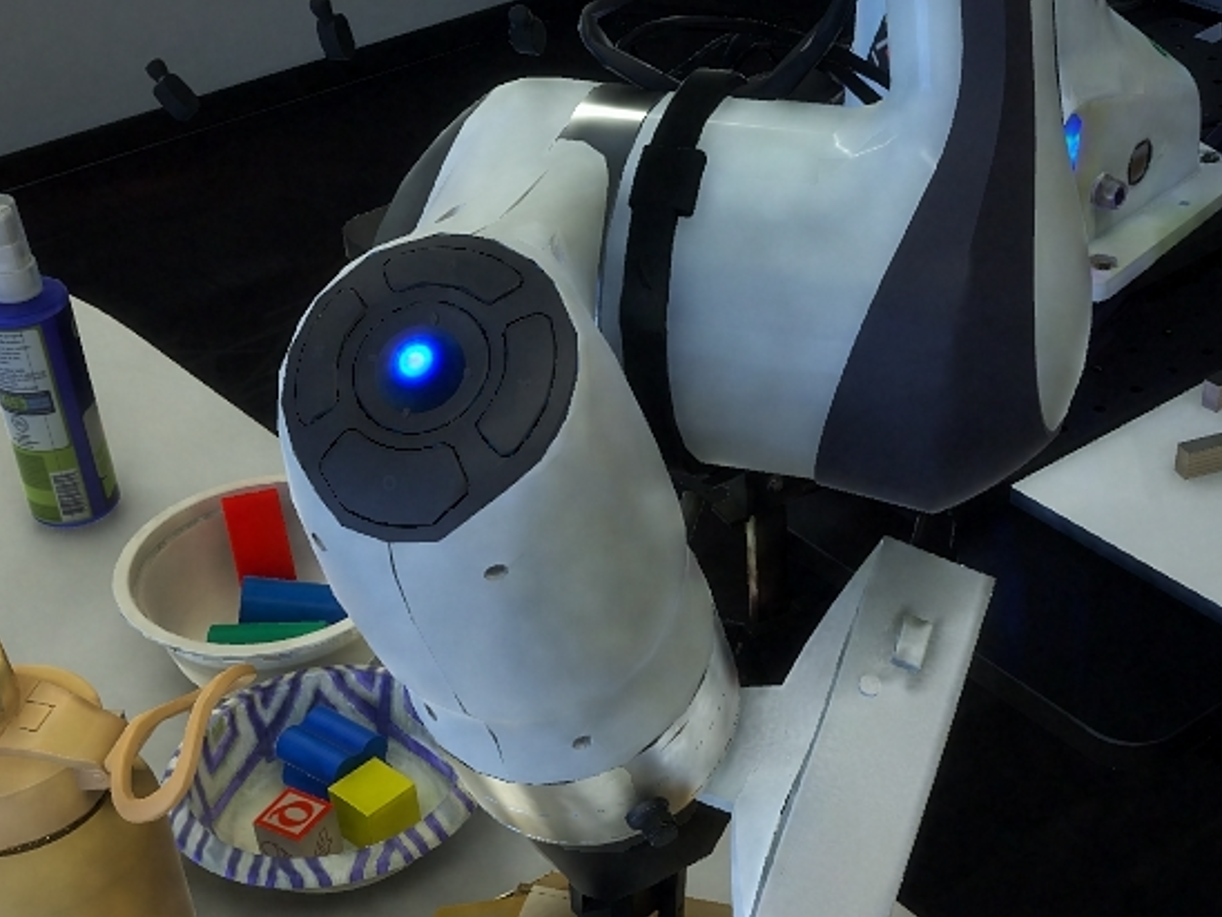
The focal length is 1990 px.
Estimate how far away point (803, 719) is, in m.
0.574
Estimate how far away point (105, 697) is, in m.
1.023
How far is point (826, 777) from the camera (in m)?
0.563
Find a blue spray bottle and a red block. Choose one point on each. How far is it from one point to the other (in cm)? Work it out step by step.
Blue spray bottle: at (72, 442), depth ≈ 110.8 cm
Red block: at (244, 512), depth ≈ 103.8 cm
Offset across the image ≈ 12.0 cm
Depth offset = 110.8 - 103.8 = 7.0 cm
Distance = √(offset across the image² + depth offset²) = √(12.0² + 7.0²) = 13.9 cm
